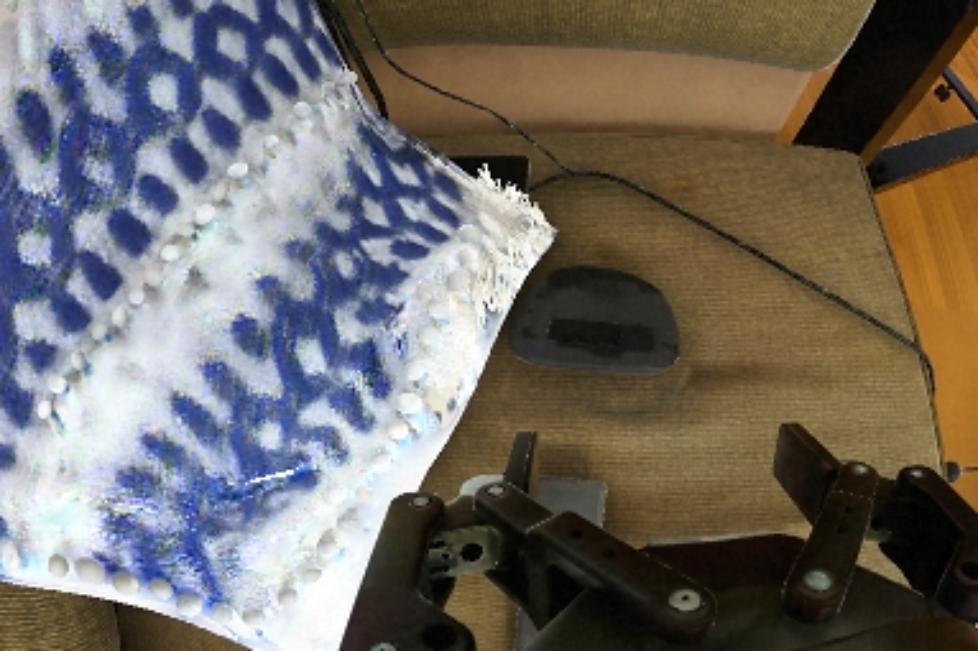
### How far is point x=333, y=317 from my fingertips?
153mm

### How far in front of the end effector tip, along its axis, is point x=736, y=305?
158mm

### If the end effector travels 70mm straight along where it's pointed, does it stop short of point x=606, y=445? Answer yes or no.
Yes

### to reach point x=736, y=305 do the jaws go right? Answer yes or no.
Yes

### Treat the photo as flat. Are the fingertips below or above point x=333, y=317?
Below

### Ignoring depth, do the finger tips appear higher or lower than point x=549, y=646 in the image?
Higher

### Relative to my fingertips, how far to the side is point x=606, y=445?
7mm to the left

